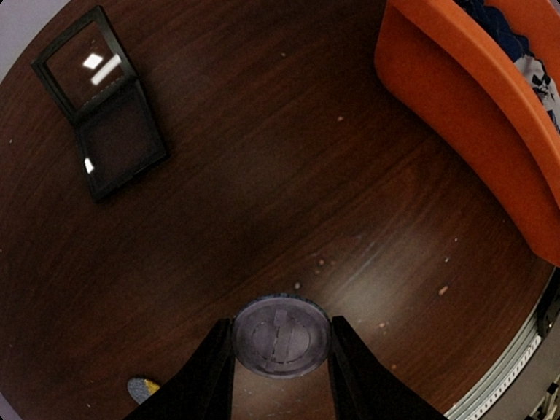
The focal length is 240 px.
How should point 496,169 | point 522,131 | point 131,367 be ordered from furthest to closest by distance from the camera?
point 131,367 → point 496,169 → point 522,131

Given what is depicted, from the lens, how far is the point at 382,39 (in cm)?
11.4

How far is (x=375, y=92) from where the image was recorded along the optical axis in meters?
0.153

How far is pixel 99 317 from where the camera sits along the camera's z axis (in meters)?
0.143

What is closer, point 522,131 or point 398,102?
point 522,131

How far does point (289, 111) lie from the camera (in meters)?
0.150

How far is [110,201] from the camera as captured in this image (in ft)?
0.469

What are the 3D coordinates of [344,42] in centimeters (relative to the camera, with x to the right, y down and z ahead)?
(5.1, -13.1, 15.2)

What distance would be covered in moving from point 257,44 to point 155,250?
164 millimetres

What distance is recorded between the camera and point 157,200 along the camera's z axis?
0.145m

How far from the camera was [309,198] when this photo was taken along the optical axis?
0.151 m

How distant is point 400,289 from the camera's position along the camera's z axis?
0.156 meters

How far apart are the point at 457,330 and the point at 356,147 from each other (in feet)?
0.631

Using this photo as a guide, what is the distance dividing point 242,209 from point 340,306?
0.094m

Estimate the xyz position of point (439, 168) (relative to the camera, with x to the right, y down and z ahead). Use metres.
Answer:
(0.124, -0.033, 0.157)

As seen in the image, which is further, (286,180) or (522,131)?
(286,180)

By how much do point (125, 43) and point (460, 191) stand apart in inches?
12.22
